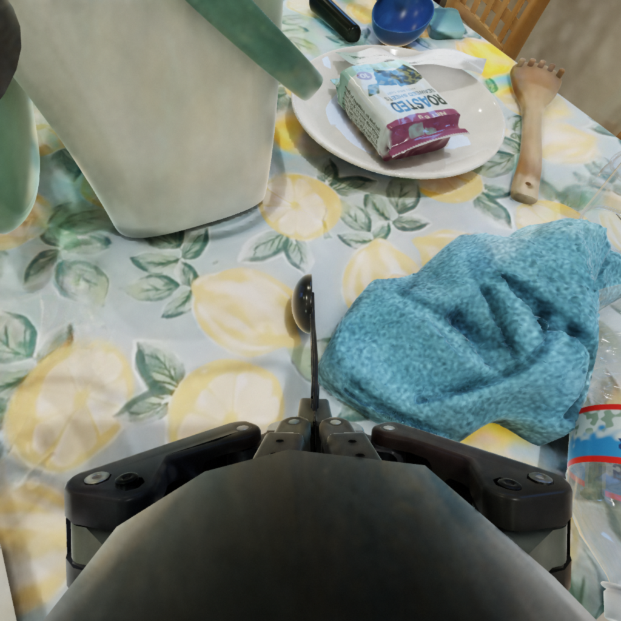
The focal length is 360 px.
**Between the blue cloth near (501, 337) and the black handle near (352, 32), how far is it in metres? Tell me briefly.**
The distance is about 0.446 metres.

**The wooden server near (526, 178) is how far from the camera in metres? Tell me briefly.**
Roughly 0.357 metres from the viewpoint.

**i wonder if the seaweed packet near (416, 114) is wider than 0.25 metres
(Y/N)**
N.

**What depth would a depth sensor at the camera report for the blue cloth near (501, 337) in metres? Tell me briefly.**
Approximately 0.224 metres.

